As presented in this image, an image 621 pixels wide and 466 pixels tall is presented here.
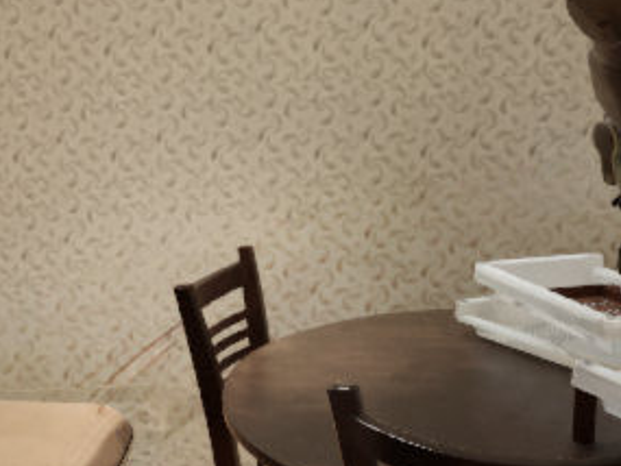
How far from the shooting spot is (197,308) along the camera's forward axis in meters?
1.614

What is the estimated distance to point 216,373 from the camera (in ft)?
5.400

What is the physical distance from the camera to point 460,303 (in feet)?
6.257

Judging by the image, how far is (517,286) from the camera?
1790mm

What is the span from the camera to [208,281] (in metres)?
1.861

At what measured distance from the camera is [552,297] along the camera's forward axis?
65.57 inches

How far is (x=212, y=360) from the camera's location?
1.635 metres

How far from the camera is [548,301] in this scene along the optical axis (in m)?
1.679
